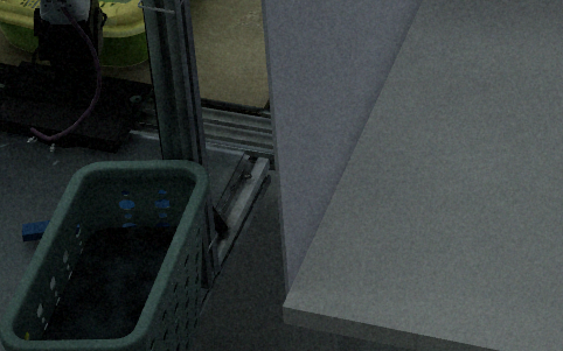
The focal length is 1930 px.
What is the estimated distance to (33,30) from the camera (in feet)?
8.922

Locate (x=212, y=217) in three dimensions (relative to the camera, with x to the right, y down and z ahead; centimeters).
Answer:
(-8.5, 5.2, 236.7)

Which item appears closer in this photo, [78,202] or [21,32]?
[78,202]

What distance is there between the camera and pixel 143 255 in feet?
7.424

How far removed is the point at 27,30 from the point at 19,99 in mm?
117

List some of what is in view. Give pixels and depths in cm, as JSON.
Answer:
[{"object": "grey-green basket", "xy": [131, 299], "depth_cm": 221.0}]

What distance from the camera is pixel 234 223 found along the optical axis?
8.200ft

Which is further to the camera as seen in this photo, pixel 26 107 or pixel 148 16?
pixel 26 107

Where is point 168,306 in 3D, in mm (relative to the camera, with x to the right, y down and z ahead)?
(-127, 147, 2165)

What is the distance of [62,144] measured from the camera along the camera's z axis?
8.621 feet

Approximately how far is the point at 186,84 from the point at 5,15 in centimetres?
60.3

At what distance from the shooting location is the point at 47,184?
8.422ft

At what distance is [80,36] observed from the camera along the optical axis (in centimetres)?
259.1

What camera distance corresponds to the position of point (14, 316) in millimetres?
2087

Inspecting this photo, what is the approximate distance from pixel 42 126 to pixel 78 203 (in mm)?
384

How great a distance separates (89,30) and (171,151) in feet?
1.227

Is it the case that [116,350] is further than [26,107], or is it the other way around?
[26,107]

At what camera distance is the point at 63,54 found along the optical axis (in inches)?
102.75
